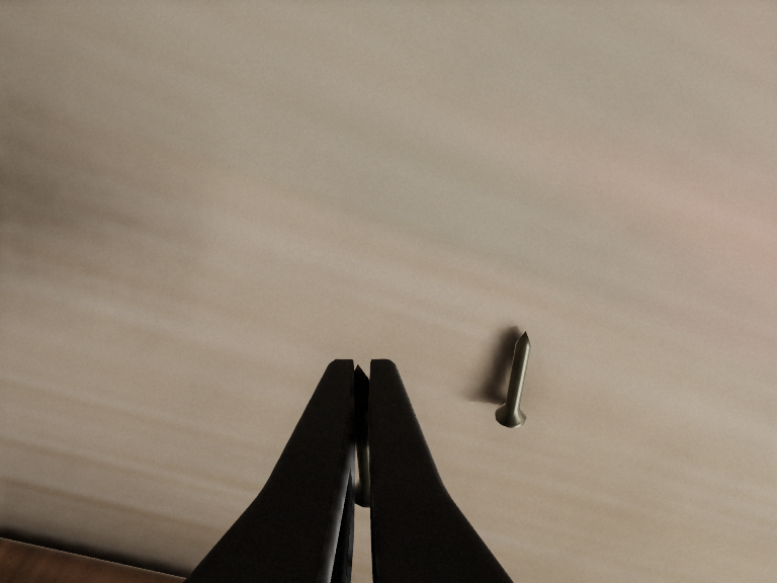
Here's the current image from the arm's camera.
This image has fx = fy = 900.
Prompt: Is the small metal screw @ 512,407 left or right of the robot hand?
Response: Should be right.

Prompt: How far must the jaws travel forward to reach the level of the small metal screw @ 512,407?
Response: 22 mm from the fingertips.

